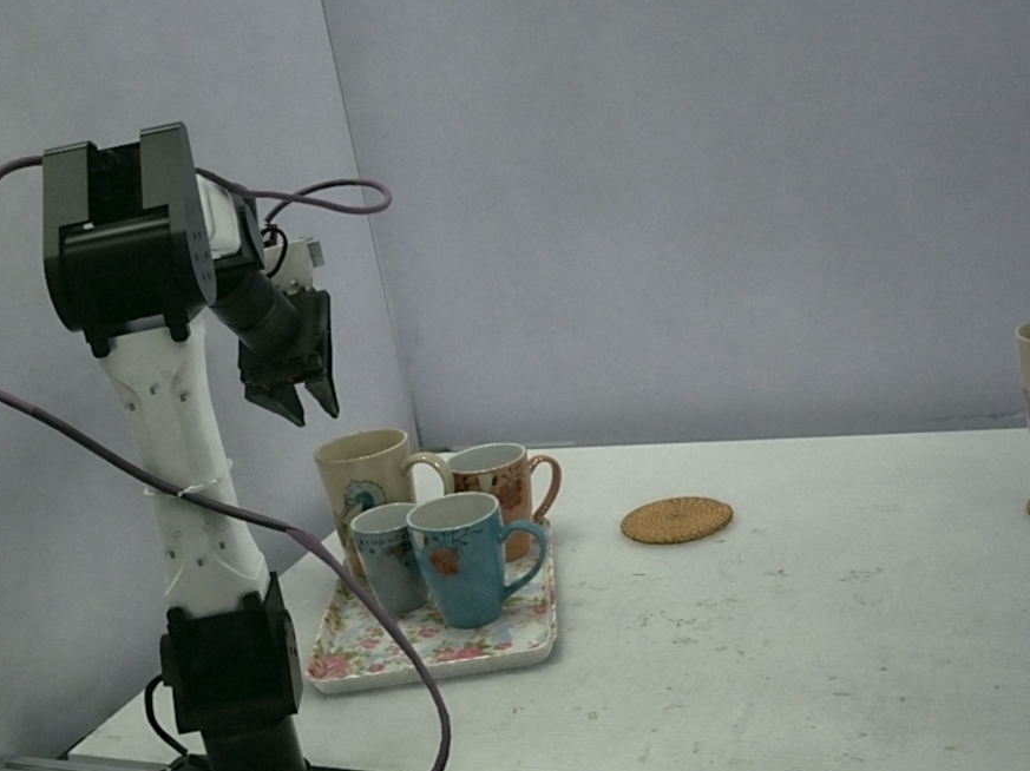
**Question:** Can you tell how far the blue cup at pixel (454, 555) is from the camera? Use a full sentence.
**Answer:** Measured from the camera, the blue cup at pixel (454, 555) is 104.5 centimeters away.

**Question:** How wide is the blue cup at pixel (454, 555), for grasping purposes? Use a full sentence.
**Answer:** The real-world width of the blue cup at pixel (454, 555) is close to 11.0 centimeters.

